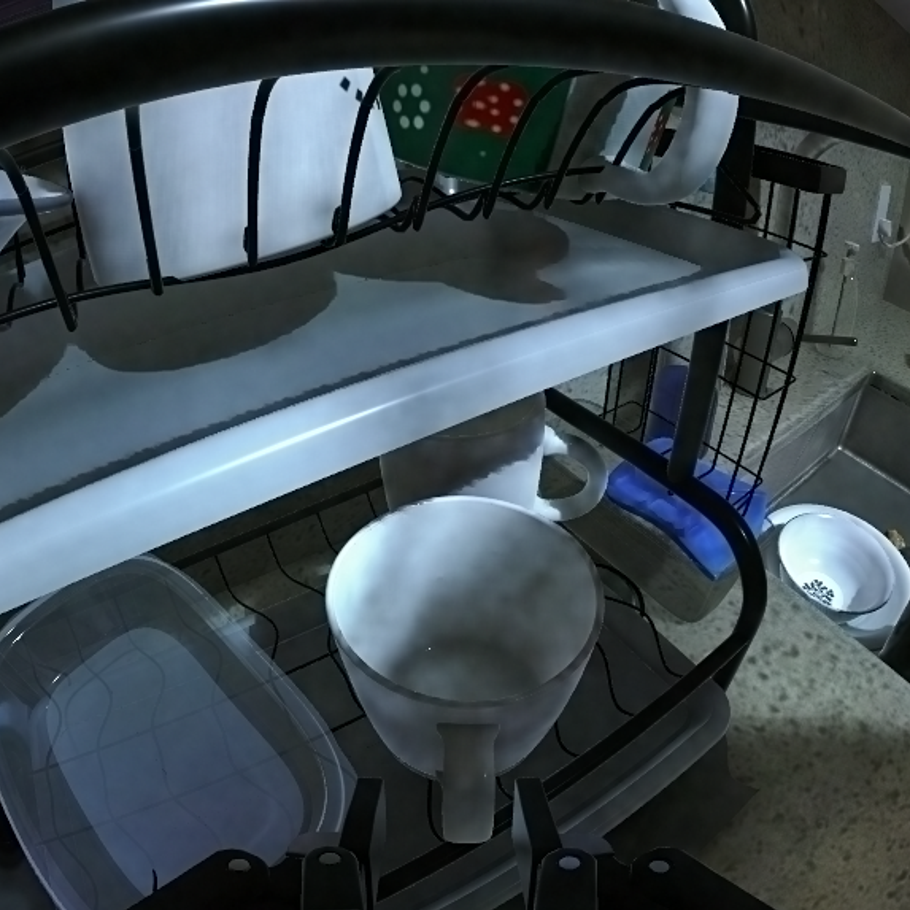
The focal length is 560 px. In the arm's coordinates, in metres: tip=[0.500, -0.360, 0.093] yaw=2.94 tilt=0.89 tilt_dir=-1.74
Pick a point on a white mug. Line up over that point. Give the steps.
White mug: pixel (462, 609)
Going straight down, the gripper lands at: (461, 880)
Offset right in the picture ≈ 0.003 m
Offset up in the picture ≈ 0.128 m
Picture right, in the arm's axes = (cos(yaw), sin(yaw)) = (cos(2.94), sin(2.94)) = (-0.980, 0.200)
Picture up, in the arm's axes = (-sin(yaw), cos(yaw)) = (-0.200, -0.980)
Move = offset right * picture right + offset up * picture up = 0.003 * (-0.980, 0.200) + 0.128 * (-0.200, -0.980) = (-0.029, -0.125) m
New position = tip + move = (0.500, -0.360) + (-0.029, -0.125) = (0.471, -0.485) m
Length of the move = sqrt((-0.029)^2 + (-0.125)^2) = 0.128 m
Lined up already (within 0.02 m)? 0.128 >= 0.02, so no
